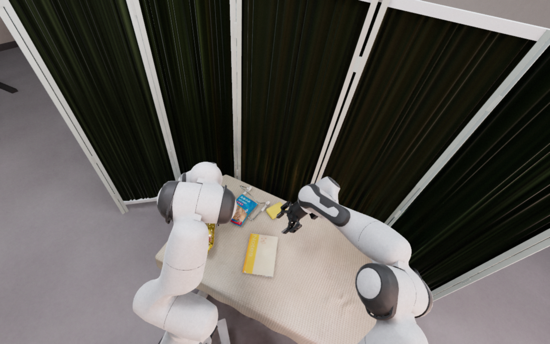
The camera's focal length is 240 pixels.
Prompt: Who's closer to the camera, point column 210, row 233 or point column 166, row 298?
Response: For point column 210, row 233 versus point column 166, row 298, closer to the camera is point column 166, row 298.

Prompt: Out of the notebook @ column 267, row 251 and point column 203, row 330, which is closer in?
Response: Between the notebook @ column 267, row 251 and point column 203, row 330, the lens is nearest to point column 203, row 330.

Prompt: Which of point column 179, row 283 and point column 478, row 23 is at the greater distance from the camera?
Response: Checking point column 179, row 283 against point column 478, row 23, the farther from the camera turns out to be point column 478, row 23.

Prompt: So is point column 456, row 19 further from the camera than 40 centimeters, would you say? True or false?
Response: true

Prompt: Quick check: how far is the notebook @ column 267, row 251 from point column 179, row 283?
Response: The estimated distance from point column 179, row 283 to the notebook @ column 267, row 251 is 64.9 centimeters.

Prompt: Depth to point column 475, row 22, please.
Response: Relative to the camera, point column 475, row 22 sits at a depth of 73.3 centimeters.

Prompt: What distance separates point column 203, row 330 from point column 478, row 23?
Response: The 3D distance between point column 203, row 330 and point column 478, row 23 comes to 122.3 centimeters.

Prompt: Compute the norm of the vector from point column 166, row 298 to point column 475, row 22.
Response: The distance from point column 166, row 298 to point column 475, row 22 is 122.7 centimeters.

